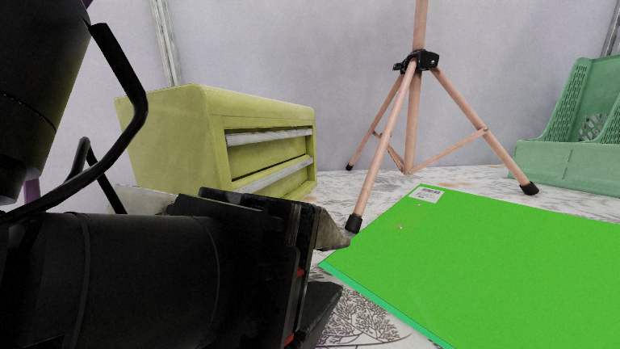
What distance separates the spot at pixel (295,212) from the camera? Roughly is fine. Tell me briefly.
Answer: 9 centimetres, roughly.
I want the depth gap: how far behind the spot at pixel (323,318) is the spot at pixel (508,5)? Roughly is fine. Tell me briefly.
Answer: Approximately 38 centimetres.
How far away from the viewer does the pink music stand located at (416,65) sit? Roughly is fine. Tell me briefly.
Answer: Close to 32 centimetres.
distance camera the spot at pixel (533,34)
Roughly is fine. Tell me briefly.
Answer: Depth: 51 centimetres.
